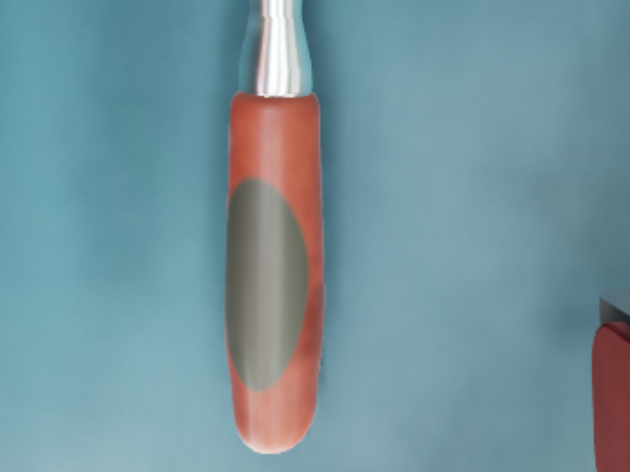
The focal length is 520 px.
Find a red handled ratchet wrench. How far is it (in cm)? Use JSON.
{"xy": [279, 102], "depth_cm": 10.4}
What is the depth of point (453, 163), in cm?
12.2
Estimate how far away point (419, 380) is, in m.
0.145
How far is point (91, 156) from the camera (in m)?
0.146
